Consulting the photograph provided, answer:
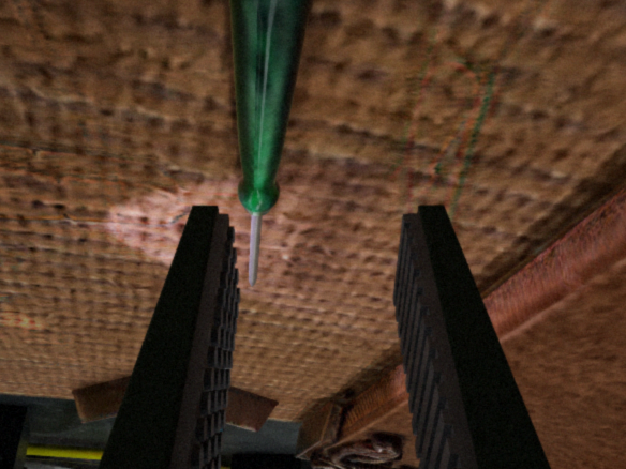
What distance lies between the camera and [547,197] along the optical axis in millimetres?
228

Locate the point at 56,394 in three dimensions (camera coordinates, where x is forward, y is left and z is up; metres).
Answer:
(0.503, 0.207, -0.129)

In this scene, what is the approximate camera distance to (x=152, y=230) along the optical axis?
0.260m

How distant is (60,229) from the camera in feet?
0.855

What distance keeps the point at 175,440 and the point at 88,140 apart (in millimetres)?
154

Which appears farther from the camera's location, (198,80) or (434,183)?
(434,183)

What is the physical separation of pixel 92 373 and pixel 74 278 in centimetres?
16.6

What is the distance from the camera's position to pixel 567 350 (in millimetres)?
274

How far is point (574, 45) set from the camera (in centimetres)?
16.5

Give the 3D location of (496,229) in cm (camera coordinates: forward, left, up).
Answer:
(24.9, -7.3, 0.2)

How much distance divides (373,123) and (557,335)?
13.1 cm

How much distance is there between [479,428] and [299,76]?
12.4 centimetres

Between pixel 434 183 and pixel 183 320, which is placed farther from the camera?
pixel 434 183

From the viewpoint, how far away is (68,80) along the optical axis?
18.3cm

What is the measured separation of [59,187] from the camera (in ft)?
0.766

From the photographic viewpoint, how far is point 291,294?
1.029 feet

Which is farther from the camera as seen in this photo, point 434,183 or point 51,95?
point 434,183
